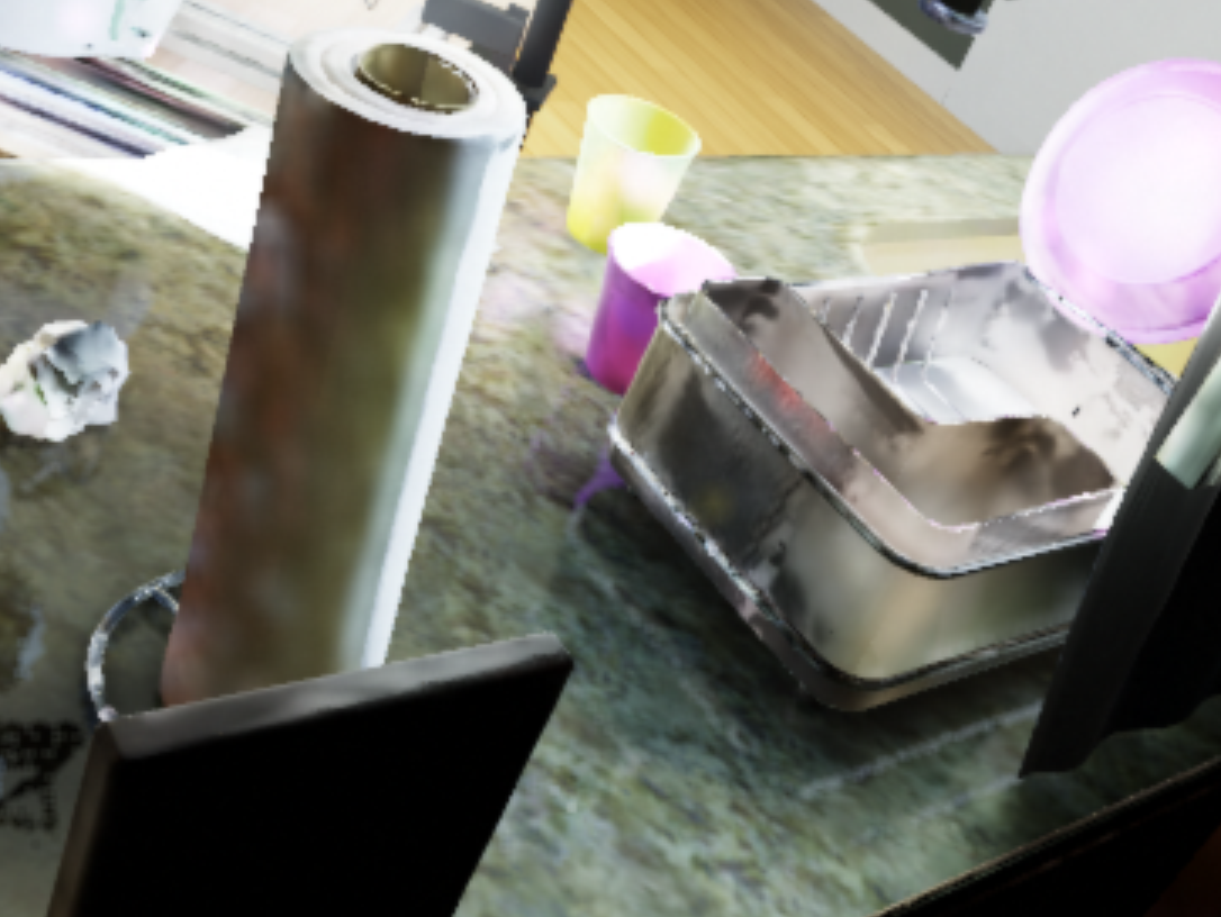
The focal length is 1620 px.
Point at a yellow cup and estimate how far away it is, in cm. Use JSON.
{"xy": [615, 176], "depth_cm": 106.5}
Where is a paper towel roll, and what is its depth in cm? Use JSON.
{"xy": [288, 571], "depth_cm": 60.2}
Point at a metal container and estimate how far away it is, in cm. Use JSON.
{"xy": [946, 514], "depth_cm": 87.3}
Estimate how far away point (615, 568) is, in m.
0.848
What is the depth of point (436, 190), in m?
0.528
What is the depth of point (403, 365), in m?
0.564
